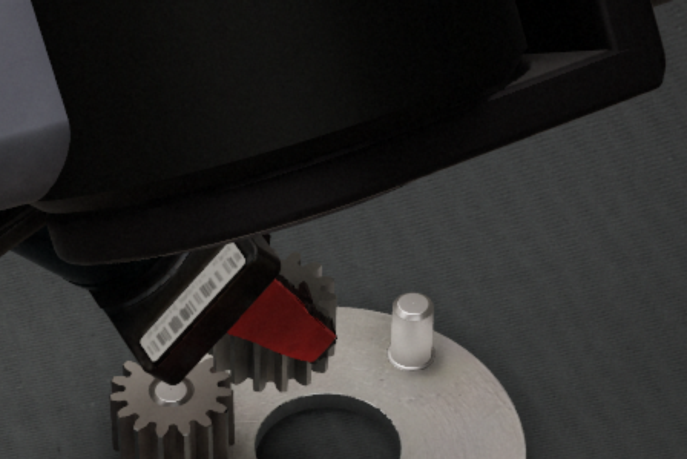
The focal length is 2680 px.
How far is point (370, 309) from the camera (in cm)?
98.7
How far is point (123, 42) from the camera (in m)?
0.409
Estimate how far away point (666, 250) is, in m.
1.007
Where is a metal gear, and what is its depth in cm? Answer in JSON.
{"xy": [197, 439], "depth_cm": 91.0}
